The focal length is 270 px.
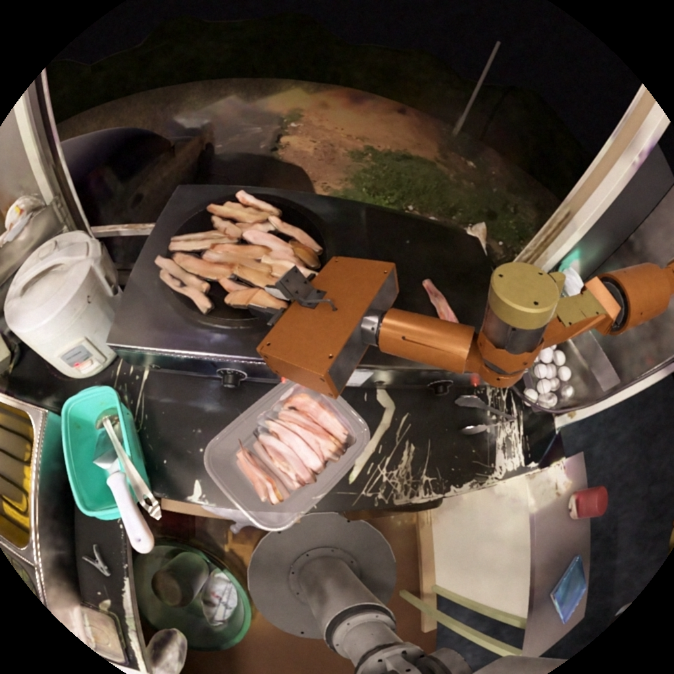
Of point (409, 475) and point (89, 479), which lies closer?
point (89, 479)

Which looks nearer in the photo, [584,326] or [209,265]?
[584,326]

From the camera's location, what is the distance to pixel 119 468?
282 millimetres

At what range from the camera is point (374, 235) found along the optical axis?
0.57 metres

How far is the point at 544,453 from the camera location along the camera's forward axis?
55.2 cm

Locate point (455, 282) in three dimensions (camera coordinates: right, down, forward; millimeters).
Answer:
(269, -123, 572)

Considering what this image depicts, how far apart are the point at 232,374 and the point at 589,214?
78.0 cm

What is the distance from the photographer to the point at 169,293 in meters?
0.40

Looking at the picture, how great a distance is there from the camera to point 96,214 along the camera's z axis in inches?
46.45

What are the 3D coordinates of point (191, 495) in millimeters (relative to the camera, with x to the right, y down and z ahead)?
(-247, 271, 366)

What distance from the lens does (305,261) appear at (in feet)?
1.55

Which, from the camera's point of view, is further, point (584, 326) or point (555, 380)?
point (555, 380)

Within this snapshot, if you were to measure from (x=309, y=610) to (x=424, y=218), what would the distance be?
51.52 inches

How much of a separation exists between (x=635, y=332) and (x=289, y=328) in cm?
80.4

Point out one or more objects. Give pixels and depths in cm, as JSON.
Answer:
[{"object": "white rice cooker", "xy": [55, 294], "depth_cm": 25.4}, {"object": "dark cylindrical container", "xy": [175, 579], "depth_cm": 56.1}, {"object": "white handled scraper", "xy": [121, 494], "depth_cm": 25.2}, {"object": "raw meat strip", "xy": [274, 497], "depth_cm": 36.9}, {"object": "red cylinder", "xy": [597, 497], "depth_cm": 39.8}]

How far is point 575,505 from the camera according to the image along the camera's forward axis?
1.488ft

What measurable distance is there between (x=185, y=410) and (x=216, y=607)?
3.431 ft

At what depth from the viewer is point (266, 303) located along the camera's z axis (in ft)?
1.14
